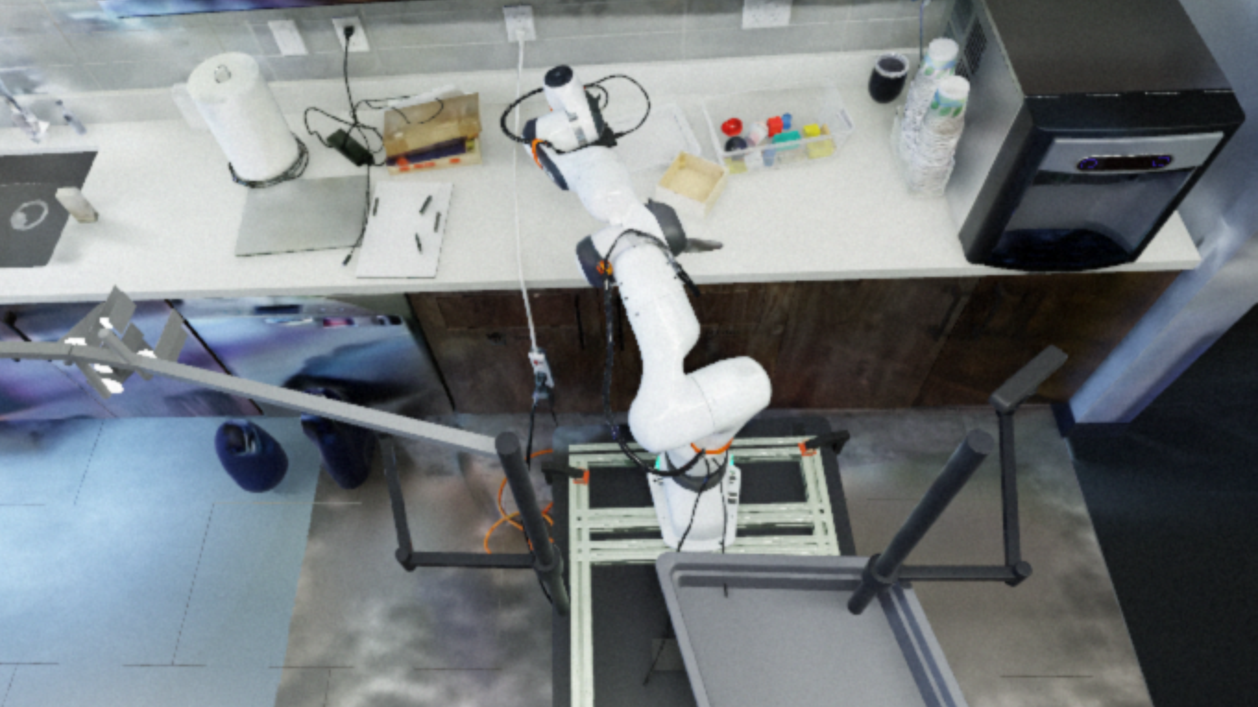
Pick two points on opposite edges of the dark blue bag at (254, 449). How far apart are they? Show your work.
Real size ≈ 15.8 cm
Endpoints: (229, 475), (269, 435)
Apparent size = √((269 − 229)² + (475 − 435)²) = 57 px
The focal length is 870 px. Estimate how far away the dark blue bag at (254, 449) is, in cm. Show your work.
Depth = focal length × real size ÷ apparent size = 870 × 15.8 ÷ 57 = 241.2 cm
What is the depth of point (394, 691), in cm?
233.5
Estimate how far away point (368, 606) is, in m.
2.472
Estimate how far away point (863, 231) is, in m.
2.034
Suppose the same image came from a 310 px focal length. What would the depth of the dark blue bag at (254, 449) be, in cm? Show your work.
Depth = focal length × real size ÷ apparent size = 310 × 15.8 ÷ 57 = 85.9 cm
